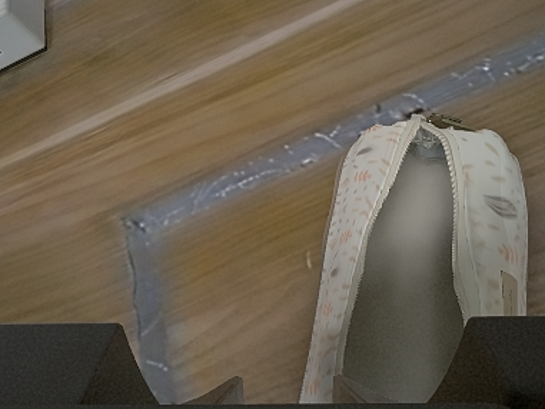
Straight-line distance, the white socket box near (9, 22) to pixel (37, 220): 16.9 cm.
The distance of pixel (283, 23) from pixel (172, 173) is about 13.2 cm.
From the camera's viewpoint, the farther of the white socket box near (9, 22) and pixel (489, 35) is the white socket box near (9, 22).
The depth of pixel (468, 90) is 26.6 cm.
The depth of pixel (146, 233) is 29.6 cm.
